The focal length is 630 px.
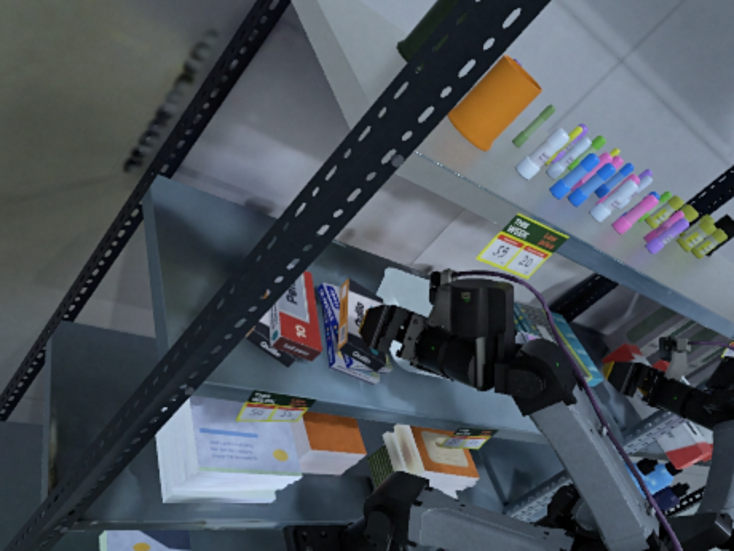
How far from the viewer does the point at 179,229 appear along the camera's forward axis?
0.916 meters

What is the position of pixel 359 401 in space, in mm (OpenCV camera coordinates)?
(-11, 185, 927)

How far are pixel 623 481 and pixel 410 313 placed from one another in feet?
1.004

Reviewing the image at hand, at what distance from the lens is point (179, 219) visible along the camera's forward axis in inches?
36.63

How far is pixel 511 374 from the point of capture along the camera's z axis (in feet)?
2.283

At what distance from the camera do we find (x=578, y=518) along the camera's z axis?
1104 millimetres

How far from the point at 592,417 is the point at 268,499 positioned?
0.661 metres

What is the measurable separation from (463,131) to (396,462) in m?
0.867

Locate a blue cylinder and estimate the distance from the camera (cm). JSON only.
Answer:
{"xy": [572, 176], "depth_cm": 81.3}

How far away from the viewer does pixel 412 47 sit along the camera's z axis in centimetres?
78.3

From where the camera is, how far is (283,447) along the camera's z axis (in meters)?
1.135

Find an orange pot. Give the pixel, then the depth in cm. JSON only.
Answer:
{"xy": [490, 114], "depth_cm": 70.8}

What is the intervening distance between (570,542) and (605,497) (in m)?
0.094

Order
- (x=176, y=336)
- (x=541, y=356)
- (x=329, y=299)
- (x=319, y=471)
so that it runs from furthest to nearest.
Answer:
(x=319, y=471) → (x=329, y=299) → (x=176, y=336) → (x=541, y=356)

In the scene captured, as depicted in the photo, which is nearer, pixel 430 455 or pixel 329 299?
pixel 329 299

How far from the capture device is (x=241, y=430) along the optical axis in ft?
3.606

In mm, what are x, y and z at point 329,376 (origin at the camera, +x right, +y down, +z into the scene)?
(-55, 146, 920)

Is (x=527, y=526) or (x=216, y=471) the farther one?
(x=216, y=471)

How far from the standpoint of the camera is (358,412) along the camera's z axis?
0.934 metres

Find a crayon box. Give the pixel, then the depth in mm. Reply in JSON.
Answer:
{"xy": [334, 355], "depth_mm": 934}
